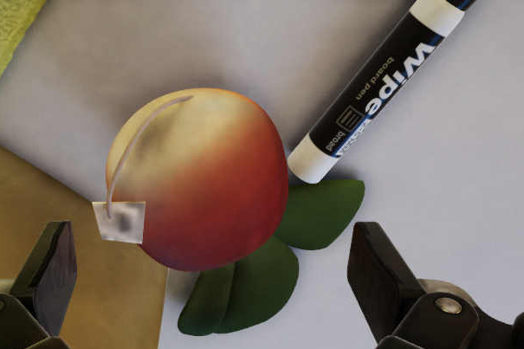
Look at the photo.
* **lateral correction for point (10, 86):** Left.
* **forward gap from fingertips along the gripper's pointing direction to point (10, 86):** 8.2 cm.
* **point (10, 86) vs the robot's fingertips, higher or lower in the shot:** Higher.
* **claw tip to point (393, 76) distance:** 9.5 cm.
